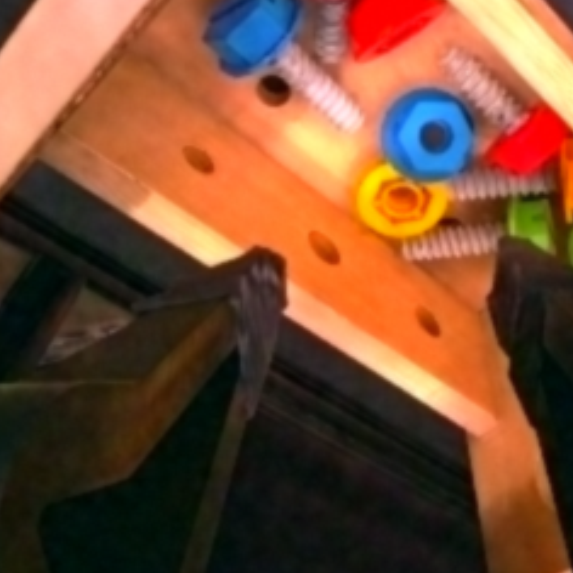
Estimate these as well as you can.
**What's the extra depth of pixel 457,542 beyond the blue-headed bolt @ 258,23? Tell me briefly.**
21.0 cm.

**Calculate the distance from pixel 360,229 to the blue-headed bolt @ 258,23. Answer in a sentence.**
They're about 10.1 cm apart.

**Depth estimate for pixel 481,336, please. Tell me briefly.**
Roughly 26.9 cm from the viewpoint.

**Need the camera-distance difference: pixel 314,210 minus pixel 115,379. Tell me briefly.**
Estimated 15.5 cm.

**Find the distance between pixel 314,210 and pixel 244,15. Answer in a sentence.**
That's roughly 8.2 cm.

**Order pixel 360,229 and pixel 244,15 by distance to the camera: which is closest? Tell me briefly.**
Going with pixel 244,15.

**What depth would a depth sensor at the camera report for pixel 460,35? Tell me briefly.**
About 19.6 cm.

